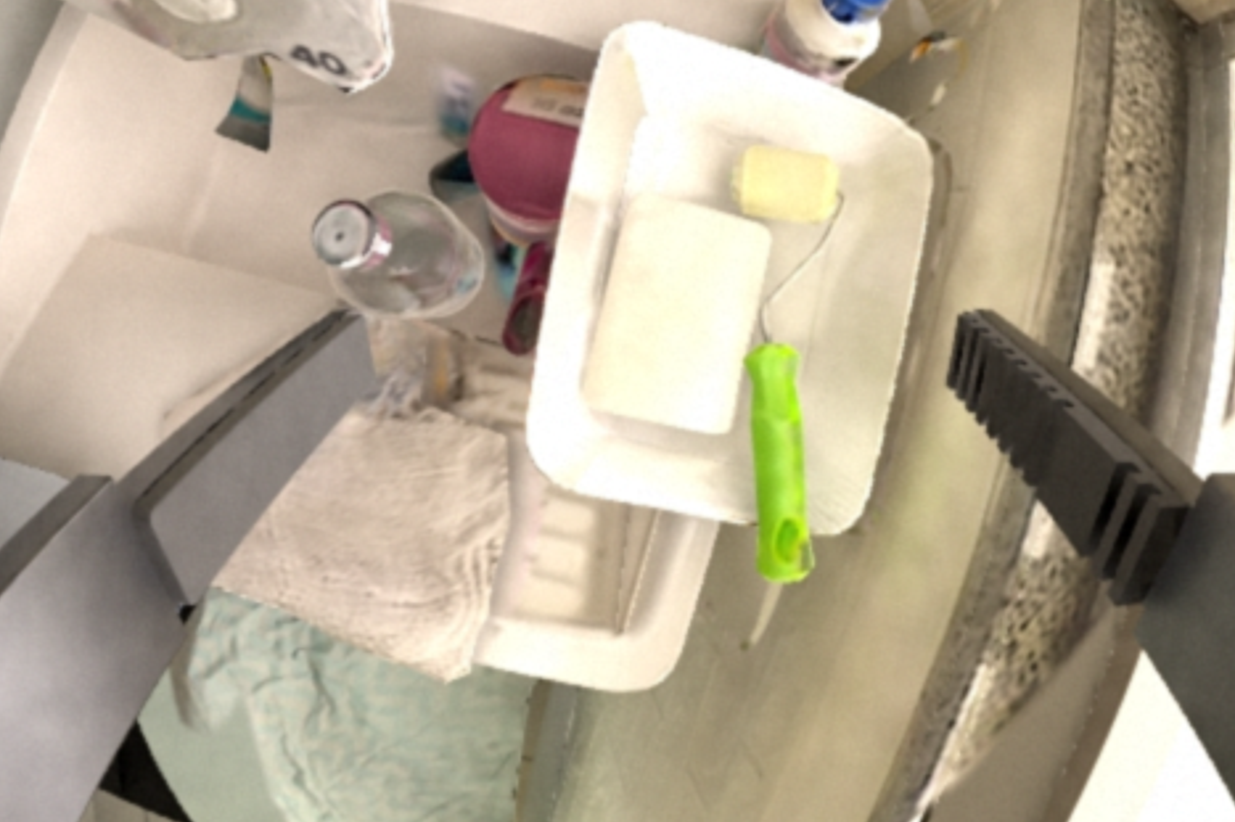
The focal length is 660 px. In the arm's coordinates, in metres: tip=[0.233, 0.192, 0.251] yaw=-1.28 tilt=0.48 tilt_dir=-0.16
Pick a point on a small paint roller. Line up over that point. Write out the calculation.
Small paint roller: at (773, 191)
Where the gripper would land: (565, 371)
Offset right in the image ≈ 0.095 m
Offset up in the image ≈ 0.088 m
Image right, in the arm's axes = (cos(yaw), sin(yaw)) = (cos(-1.28), sin(-1.28)) = (0.287, -0.958)
Image up, in the arm's axes = (-sin(yaw), cos(yaw)) = (0.958, 0.287)
Move = offset right × image right + offset up × image up = 0.095 × (0.287, -0.958) + 0.088 × (0.958, 0.287) = (0.112, -0.066) m
Goal = tip + move = (0.233, 0.192) + (0.112, -0.066) = (0.345, 0.126) m
Distance to move = √(0.112² + (-0.066)²) = 0.130 m
Lined up already (within 0.02 m)? 0.130 ≥ 0.02, so no
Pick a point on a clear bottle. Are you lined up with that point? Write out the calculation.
Clear bottle: at (392, 281)
Where the gripper would land: (565, 371)
Offset right in the image ≈ -0.088 m
Offset up in the image ≈ 0.048 m
Image right, in the arm's axes = (cos(yaw), sin(yaw)) = (cos(-1.28), sin(-1.28)) = (0.287, -0.958)
Image up, in the arm's axes = (-sin(yaw), cos(yaw)) = (0.958, 0.287)
Move = offset right × image right + offset up × image up = -0.088 × (0.287, -0.958) + 0.048 × (0.958, 0.287) = (0.021, 0.098) m
Goal = tip + move = (0.233, 0.192) + (0.021, 0.098) = (0.254, 0.290) m
Distance to move = √(0.021² + 0.098²) = 0.100 m
Lined up (within 0.02 m)? 0.100 ≥ 0.02, so no
